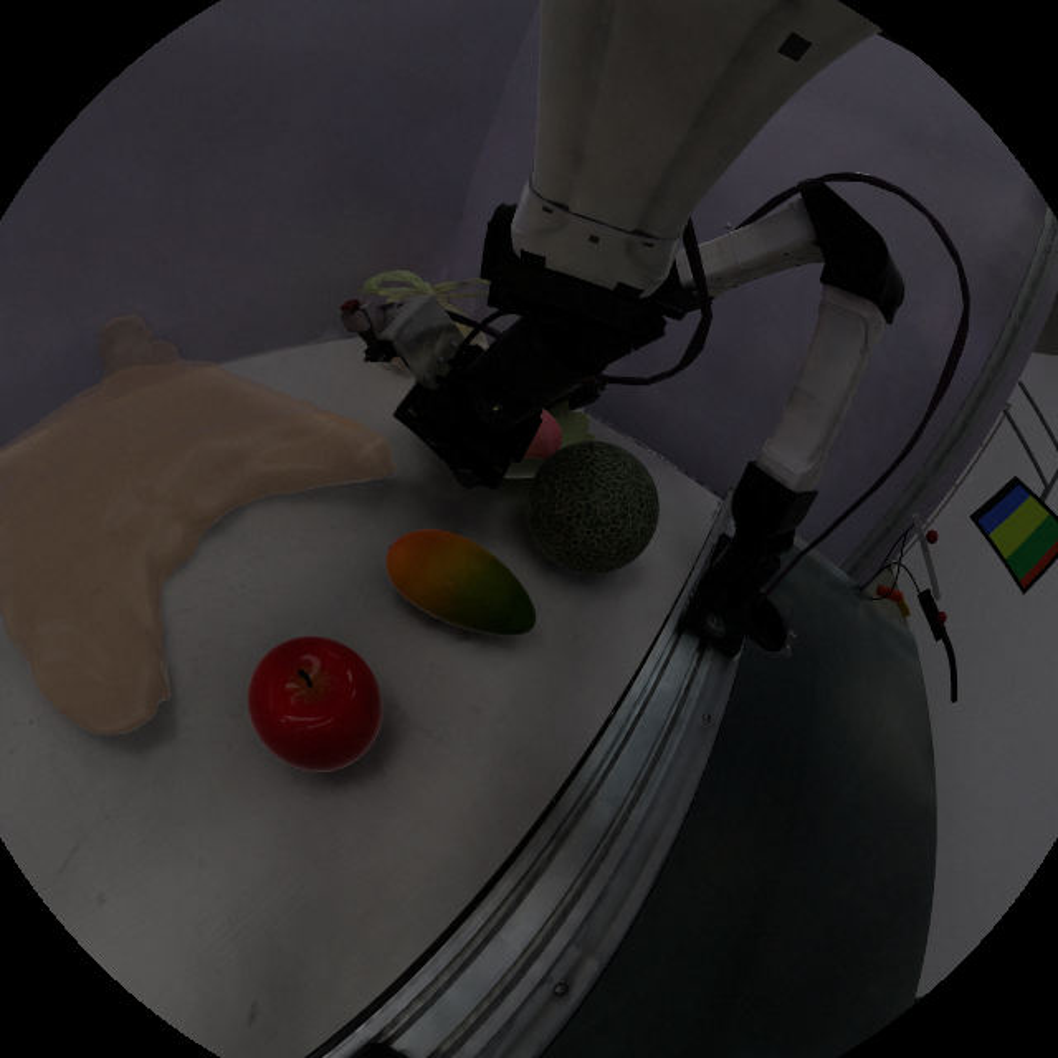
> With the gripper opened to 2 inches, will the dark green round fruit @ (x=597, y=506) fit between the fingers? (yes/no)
No
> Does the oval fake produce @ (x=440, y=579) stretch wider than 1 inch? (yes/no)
Yes
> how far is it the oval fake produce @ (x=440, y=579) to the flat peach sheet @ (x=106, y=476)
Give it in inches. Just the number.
13
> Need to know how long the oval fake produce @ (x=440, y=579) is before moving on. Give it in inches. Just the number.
5
